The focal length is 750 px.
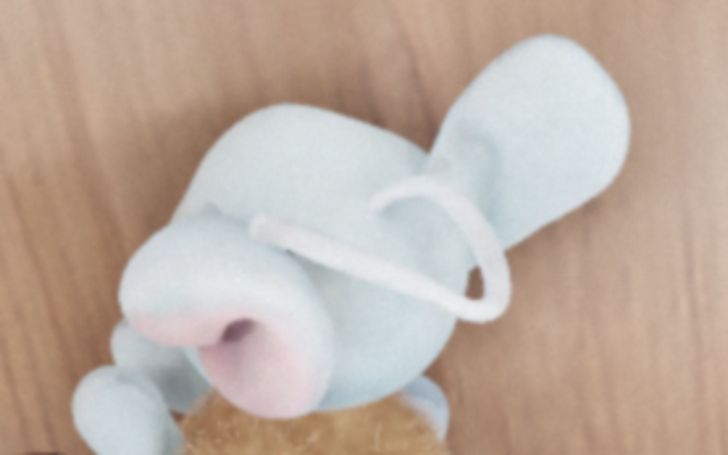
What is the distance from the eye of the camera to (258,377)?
0.213 ft

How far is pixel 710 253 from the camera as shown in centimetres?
11.7

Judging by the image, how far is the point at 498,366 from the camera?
11.4cm

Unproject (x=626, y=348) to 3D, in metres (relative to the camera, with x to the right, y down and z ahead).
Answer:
(0.038, 0.018, 0.117)

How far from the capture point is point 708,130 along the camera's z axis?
0.11m

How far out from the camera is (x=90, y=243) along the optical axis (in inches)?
3.97

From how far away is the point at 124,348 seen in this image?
90mm

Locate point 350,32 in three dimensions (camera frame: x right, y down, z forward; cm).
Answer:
(-0.2, -2.6, 10.3)

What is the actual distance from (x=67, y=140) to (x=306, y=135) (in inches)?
1.49

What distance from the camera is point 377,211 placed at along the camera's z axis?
0.08m

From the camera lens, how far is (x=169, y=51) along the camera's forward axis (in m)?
0.10

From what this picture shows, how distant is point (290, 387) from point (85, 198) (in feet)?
0.17

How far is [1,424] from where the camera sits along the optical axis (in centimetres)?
10.3

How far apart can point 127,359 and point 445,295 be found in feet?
0.14

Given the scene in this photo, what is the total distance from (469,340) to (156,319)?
0.06 meters

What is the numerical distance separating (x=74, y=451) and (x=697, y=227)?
0.10 meters

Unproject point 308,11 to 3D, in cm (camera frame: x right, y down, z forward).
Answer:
(-0.8, -2.8, 10.1)
